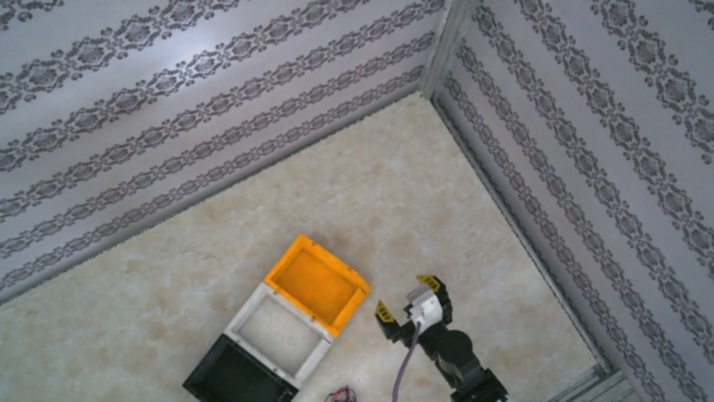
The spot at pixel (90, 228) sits 1.16 metres from the camera.
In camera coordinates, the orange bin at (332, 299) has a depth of 1.26 metres.
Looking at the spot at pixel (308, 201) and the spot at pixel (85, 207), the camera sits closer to the spot at pixel (85, 207).
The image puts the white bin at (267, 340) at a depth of 1.23 metres.
